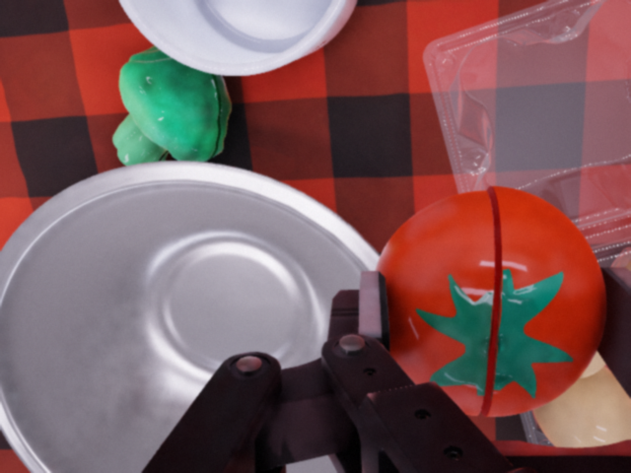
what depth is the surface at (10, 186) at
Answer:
Around 33.0 centimetres.
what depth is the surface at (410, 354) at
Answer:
Around 15.3 centimetres.
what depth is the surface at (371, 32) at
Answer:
Around 28.9 centimetres.
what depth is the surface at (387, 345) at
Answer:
Around 12.9 centimetres.
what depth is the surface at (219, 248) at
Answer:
Around 33.0 centimetres.
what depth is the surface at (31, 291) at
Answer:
Around 28.0 centimetres.
